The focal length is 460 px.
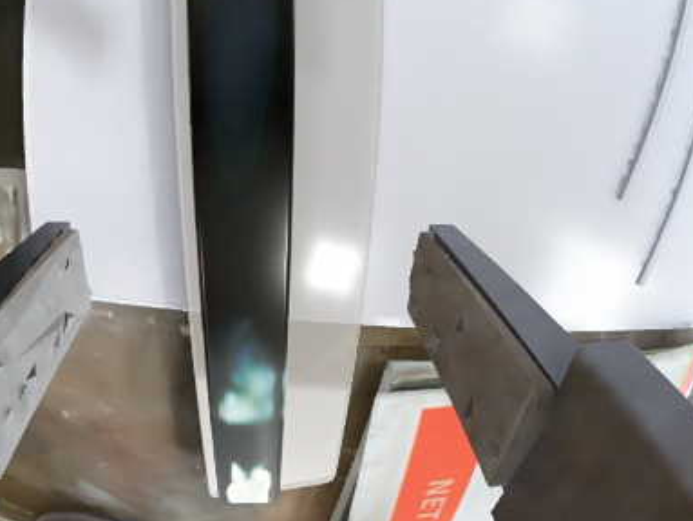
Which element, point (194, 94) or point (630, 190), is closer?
point (194, 94)

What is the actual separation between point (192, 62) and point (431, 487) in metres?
0.190

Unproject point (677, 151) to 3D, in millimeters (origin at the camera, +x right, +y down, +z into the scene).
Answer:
(140, -41, 153)

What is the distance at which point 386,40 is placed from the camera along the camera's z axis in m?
0.117

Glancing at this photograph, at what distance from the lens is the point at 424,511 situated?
0.194 metres

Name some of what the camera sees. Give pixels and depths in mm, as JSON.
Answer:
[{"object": "long straightedge ruler", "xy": [266, 71], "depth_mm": 102}, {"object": "large white board", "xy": [522, 102], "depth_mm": 132}]

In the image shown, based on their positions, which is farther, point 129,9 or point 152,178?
point 152,178

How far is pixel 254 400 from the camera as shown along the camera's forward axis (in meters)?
0.148

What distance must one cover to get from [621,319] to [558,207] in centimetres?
7.7

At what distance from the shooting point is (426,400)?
0.164m

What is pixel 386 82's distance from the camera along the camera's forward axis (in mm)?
122

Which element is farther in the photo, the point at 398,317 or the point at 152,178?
the point at 398,317

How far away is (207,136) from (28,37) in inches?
2.50

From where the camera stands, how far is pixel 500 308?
0.170 feet

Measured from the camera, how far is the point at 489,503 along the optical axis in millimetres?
199

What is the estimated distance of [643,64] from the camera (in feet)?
0.439

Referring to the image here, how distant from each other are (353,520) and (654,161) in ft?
0.652

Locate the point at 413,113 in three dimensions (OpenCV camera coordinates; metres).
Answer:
(0.021, -0.042, 0.128)
